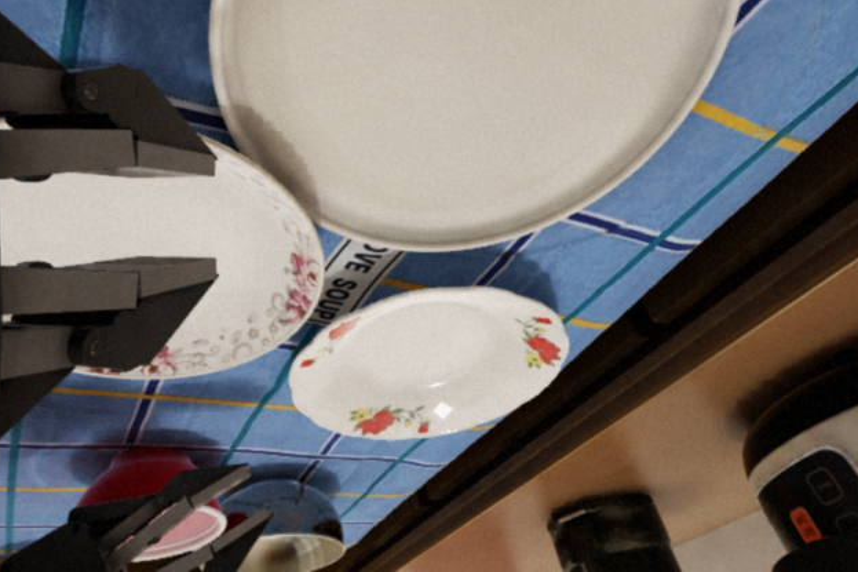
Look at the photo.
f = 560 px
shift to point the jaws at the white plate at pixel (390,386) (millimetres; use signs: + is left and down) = [-23, +126]
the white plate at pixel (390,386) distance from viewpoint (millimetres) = 405
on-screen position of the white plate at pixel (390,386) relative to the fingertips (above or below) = below
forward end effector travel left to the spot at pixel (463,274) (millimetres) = 187
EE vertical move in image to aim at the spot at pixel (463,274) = down
